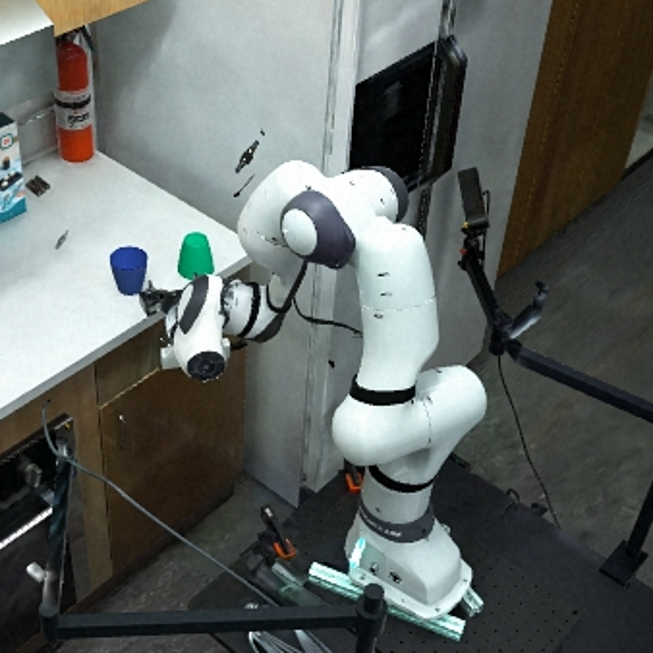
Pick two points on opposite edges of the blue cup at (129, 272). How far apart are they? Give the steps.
True size ≈ 10.4 cm
Edges: (129, 245), (129, 295)
Apparent size = 295 − 245 = 50 px
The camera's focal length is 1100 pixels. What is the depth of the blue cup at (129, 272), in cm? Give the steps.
Distance from the camera = focal length × true size ÷ apparent size = 1100 × 10.4 ÷ 50 = 228.8 cm
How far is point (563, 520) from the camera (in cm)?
297.8
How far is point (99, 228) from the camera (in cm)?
244.5
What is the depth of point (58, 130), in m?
2.601
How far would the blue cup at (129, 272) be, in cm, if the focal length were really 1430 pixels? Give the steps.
Distance from the camera = focal length × true size ÷ apparent size = 1430 × 10.4 ÷ 50 = 297.4 cm
